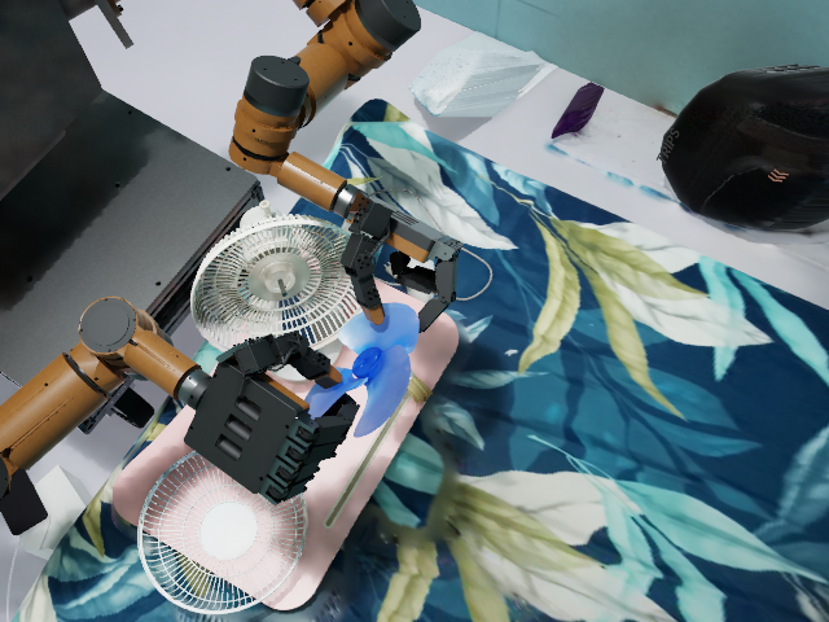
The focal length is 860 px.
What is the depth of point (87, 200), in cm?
157.0
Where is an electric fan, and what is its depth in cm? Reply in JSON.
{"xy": [277, 290], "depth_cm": 134.8}
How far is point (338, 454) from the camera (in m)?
1.486
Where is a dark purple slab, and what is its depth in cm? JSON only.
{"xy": [574, 113], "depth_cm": 210.0}
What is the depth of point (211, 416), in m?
1.044
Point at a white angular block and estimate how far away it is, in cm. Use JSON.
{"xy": [443, 91], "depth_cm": 197.0}
